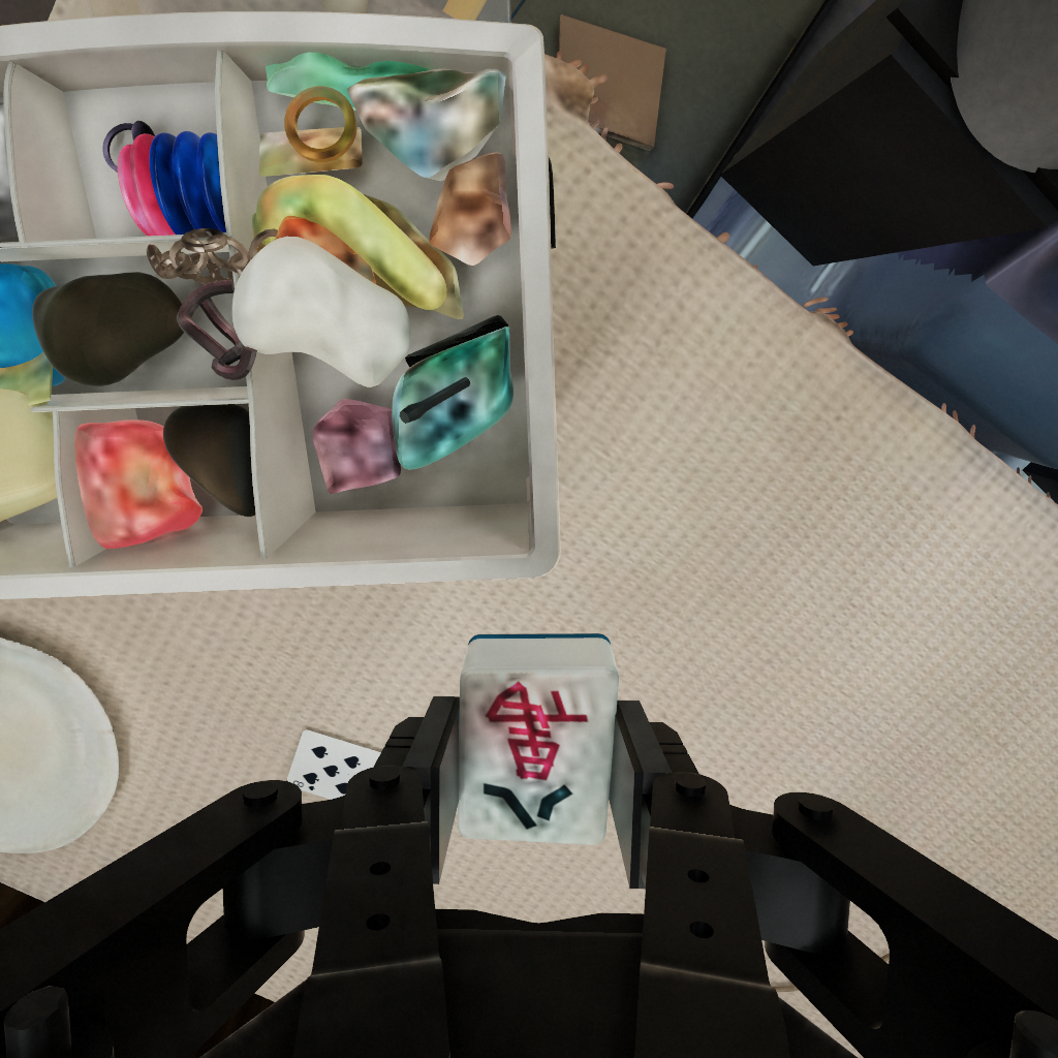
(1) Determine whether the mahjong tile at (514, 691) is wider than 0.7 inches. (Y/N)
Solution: Y.
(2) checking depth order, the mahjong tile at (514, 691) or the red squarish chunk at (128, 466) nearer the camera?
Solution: mahjong tile
